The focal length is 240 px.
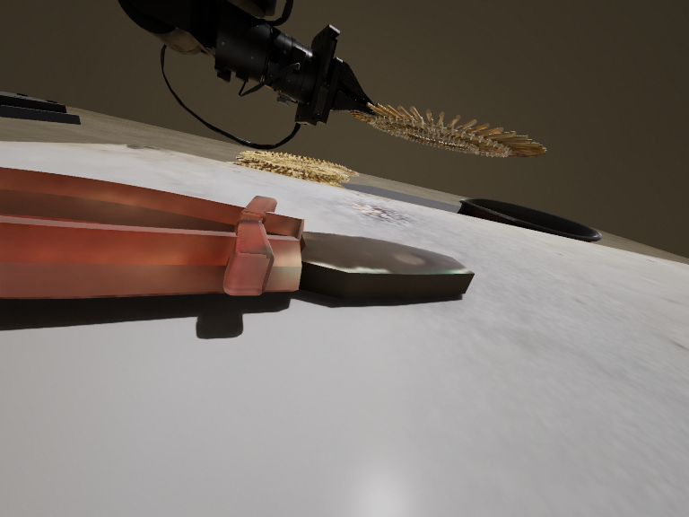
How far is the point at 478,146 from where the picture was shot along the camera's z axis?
388mm

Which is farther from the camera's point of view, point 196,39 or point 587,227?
point 587,227

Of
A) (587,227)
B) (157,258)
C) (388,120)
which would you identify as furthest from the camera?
(587,227)

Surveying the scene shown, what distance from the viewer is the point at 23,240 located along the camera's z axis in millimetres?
43

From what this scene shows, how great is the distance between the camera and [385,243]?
99 mm

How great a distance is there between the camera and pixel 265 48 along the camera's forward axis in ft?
0.85

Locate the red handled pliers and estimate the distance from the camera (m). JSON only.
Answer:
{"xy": [76, 252], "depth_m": 0.045}

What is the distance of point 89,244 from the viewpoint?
1.82 inches

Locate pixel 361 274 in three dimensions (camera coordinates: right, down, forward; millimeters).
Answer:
(5, 5, 70)

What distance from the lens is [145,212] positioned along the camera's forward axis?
0.245 ft

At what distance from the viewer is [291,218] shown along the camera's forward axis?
0.267 feet

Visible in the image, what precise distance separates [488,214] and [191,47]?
0.79 m

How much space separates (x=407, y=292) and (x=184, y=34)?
0.35m

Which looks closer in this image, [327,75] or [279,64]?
[279,64]

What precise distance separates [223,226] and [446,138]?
1.269ft

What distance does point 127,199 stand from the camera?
7.4cm

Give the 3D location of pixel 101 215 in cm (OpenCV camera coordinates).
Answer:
(-7.4, -1.3, 7.4)

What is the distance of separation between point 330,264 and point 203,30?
337 millimetres
